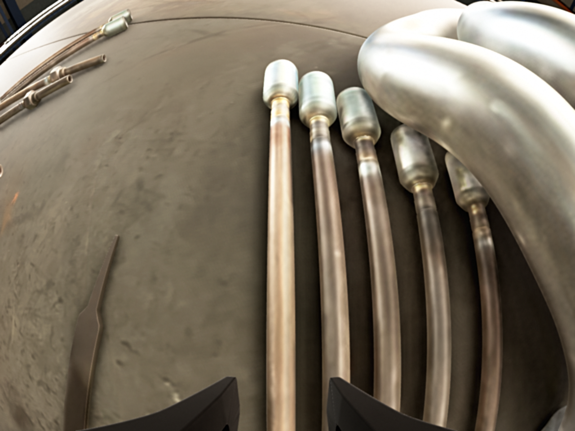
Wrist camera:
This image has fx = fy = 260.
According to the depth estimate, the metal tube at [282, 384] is 94 millimeters from the camera.
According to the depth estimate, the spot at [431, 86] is 96 millimeters from the camera.
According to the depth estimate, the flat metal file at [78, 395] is 92 millimeters from the camera.
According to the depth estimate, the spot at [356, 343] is 119 millimeters from the camera.
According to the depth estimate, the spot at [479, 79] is 74 millimeters from the camera.
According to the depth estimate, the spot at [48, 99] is 229 millimeters from the camera.
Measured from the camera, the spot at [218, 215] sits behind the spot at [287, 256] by 30 millimeters.
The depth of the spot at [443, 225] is 149 millimeters.
